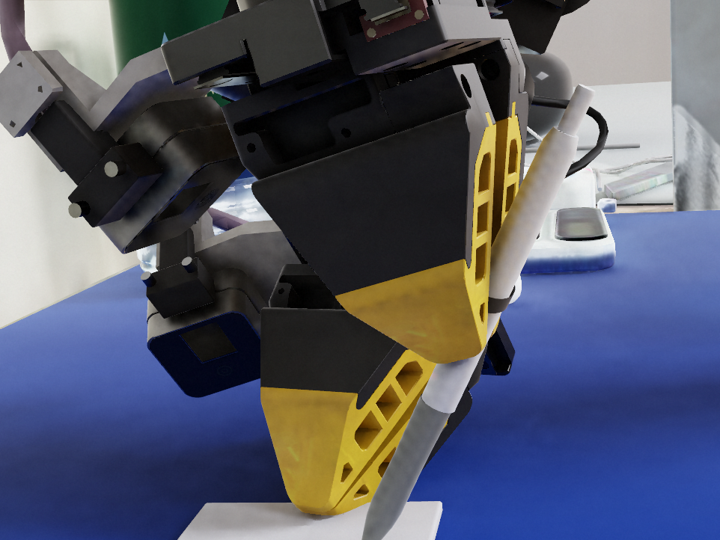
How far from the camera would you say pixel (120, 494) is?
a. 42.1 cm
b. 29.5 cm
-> a
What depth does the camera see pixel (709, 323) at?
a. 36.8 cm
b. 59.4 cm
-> b
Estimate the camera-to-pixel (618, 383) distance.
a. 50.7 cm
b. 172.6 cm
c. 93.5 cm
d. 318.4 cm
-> a
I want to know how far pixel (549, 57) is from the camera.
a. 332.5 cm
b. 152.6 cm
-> b
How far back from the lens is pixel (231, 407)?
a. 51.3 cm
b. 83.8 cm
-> a
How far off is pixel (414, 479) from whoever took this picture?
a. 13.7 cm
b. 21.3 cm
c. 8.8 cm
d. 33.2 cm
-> d
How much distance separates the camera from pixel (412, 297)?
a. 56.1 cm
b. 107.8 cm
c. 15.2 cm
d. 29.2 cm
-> d
